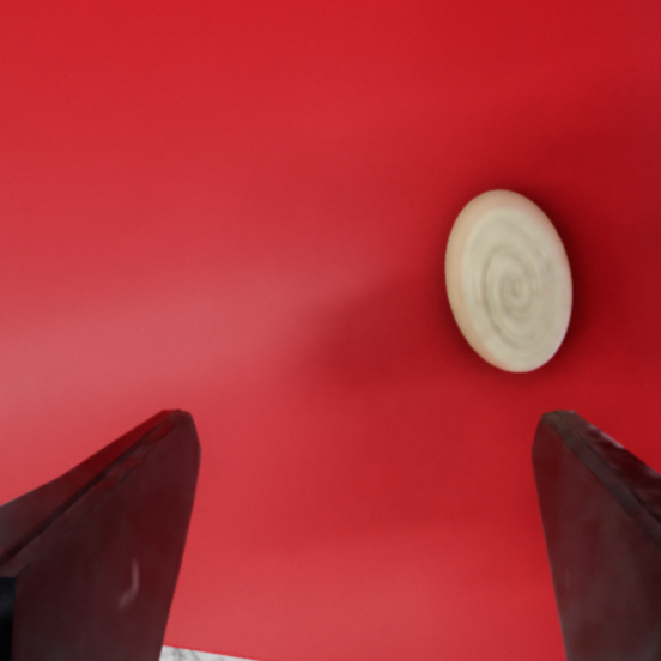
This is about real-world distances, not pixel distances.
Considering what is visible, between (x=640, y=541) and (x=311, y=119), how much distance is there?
0.120 m

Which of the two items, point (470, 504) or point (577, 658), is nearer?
point (577, 658)

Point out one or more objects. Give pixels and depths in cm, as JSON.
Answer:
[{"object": "cream chocolate", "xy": [498, 252], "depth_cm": 16.9}]

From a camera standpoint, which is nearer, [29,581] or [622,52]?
[29,581]

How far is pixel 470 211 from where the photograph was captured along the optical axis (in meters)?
0.176

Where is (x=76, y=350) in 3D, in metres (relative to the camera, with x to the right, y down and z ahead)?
(-0.059, 0.005, 0.197)

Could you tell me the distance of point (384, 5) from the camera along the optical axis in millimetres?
176

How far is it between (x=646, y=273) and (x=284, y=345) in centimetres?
8.2

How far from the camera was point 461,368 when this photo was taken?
0.615 feet

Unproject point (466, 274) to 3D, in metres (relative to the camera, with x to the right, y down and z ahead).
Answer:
(0.028, -0.011, 0.171)

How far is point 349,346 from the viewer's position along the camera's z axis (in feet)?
0.622

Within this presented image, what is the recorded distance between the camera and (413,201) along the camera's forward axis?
0.182m

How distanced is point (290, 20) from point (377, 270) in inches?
2.22

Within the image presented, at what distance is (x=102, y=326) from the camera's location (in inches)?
7.69

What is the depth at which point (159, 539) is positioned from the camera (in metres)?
0.129

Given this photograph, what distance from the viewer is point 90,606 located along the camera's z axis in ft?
0.333

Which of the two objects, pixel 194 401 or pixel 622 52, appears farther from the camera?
pixel 194 401

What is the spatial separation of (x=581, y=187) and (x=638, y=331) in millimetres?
34
